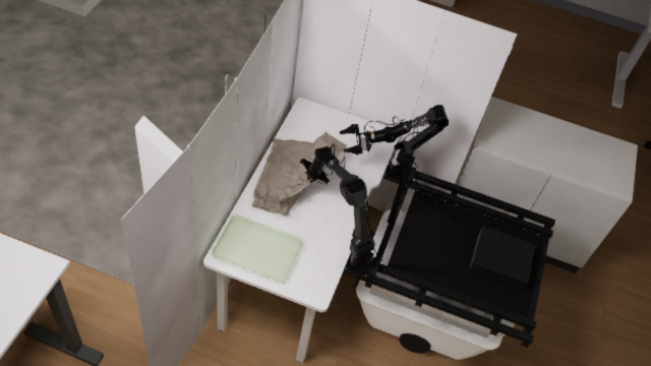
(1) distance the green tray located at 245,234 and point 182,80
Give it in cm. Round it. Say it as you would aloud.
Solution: one hundred ninety-three centimetres
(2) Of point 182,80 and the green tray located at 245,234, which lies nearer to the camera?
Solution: the green tray located at 245,234
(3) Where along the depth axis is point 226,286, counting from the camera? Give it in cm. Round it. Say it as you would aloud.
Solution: three hundred thirty-one centimetres
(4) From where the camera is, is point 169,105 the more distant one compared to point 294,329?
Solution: yes
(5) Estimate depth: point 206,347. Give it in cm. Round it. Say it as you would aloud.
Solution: three hundred fifty-nine centimetres
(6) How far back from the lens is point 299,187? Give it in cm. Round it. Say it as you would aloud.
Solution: three hundred twenty-three centimetres
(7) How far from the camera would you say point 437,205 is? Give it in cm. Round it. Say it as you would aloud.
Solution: three hundred forty-three centimetres
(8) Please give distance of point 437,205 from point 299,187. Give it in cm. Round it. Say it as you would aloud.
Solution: seventy-one centimetres
